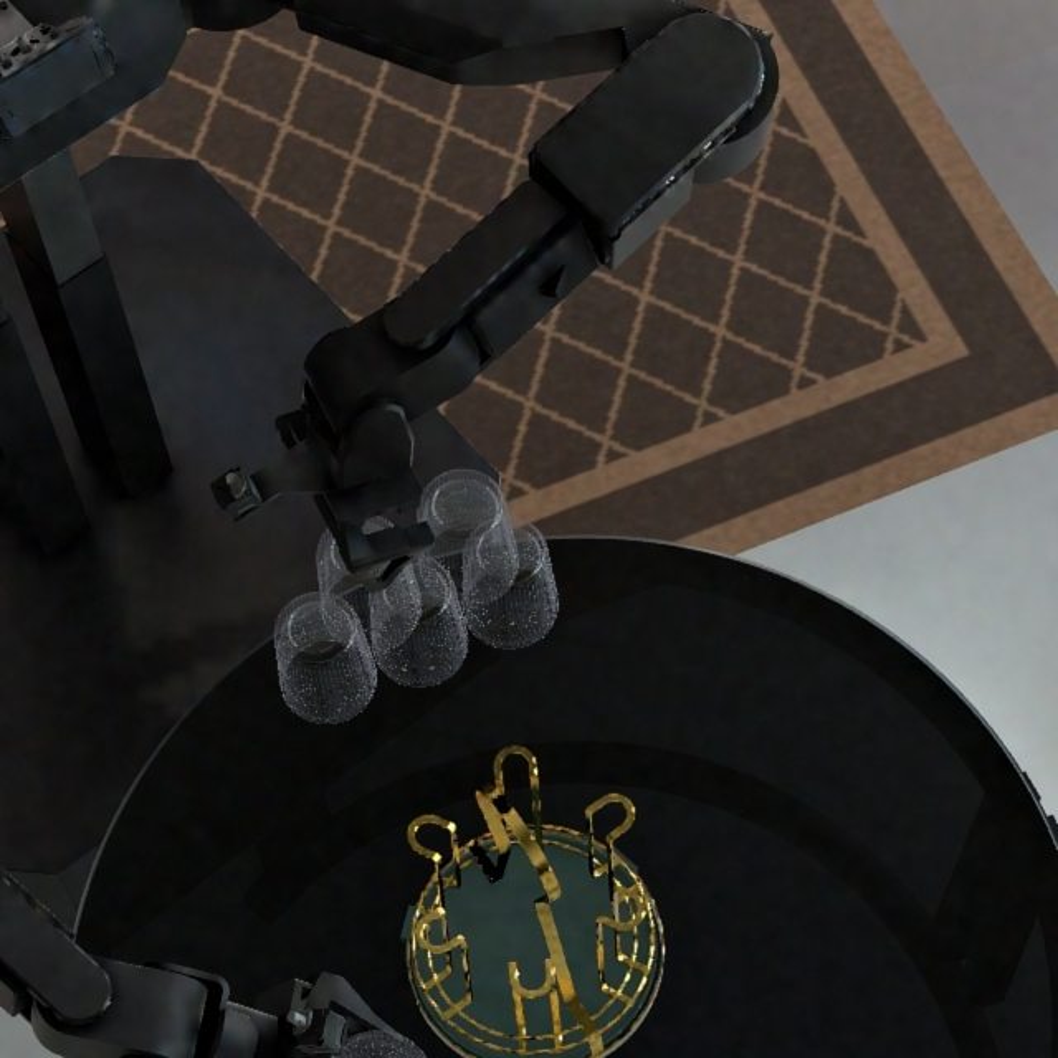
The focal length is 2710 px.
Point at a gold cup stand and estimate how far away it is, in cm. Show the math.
Pixel: (582, 934)
Edge pixels: (418, 901), (654, 901)
Apparent size = 654 - 418 = 236 px
Actual size ~ 18.4 cm
Distance from the camera = focal length * actual size / apparent size = 2710 * 18.4 / 236 = 211.3 cm
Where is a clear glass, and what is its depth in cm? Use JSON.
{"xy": [473, 551], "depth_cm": 205.7}
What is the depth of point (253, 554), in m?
2.493
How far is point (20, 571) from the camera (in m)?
2.495
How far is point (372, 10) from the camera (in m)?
1.874
